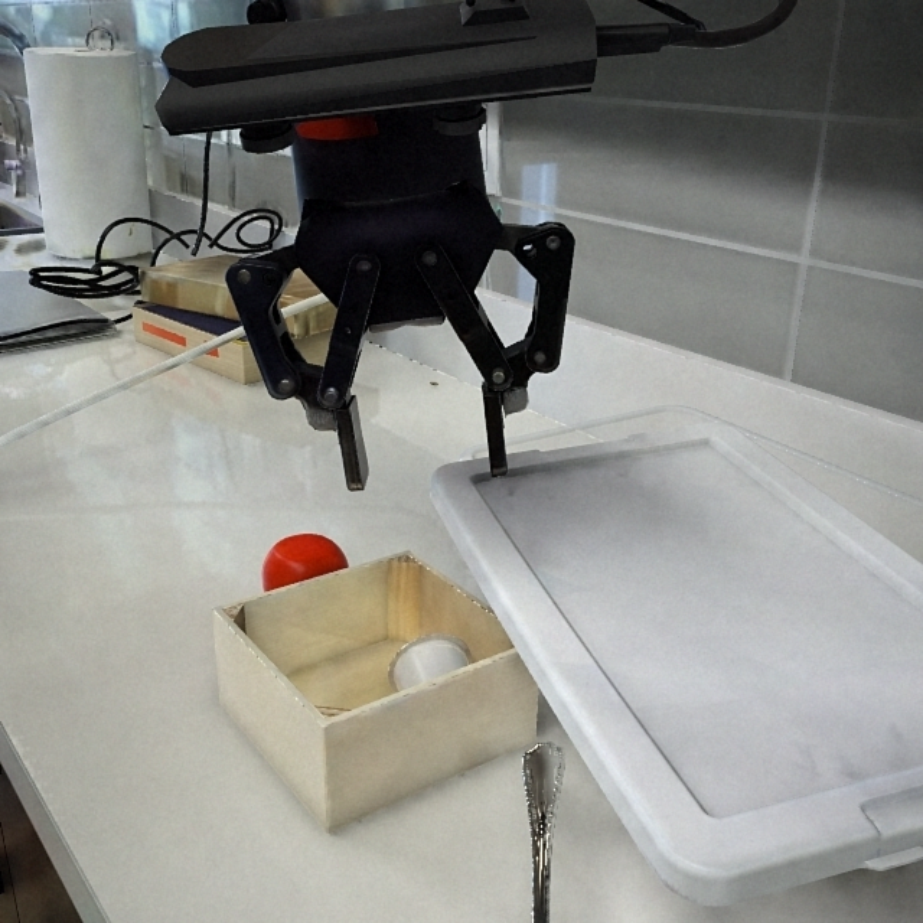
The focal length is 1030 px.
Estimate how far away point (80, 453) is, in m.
0.96
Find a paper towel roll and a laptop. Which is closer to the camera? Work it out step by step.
Paper towel roll: at (78, 136), depth ≈ 168.6 cm
Laptop: at (51, 310), depth ≈ 138.6 cm
Comparison: 138.6 < 168.6
Closer: laptop
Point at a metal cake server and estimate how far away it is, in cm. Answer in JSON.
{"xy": [538, 789], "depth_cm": 46.0}
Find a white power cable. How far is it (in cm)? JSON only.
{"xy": [131, 380], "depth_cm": 94.9}
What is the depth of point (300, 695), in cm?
50.2
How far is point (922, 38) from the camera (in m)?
0.69
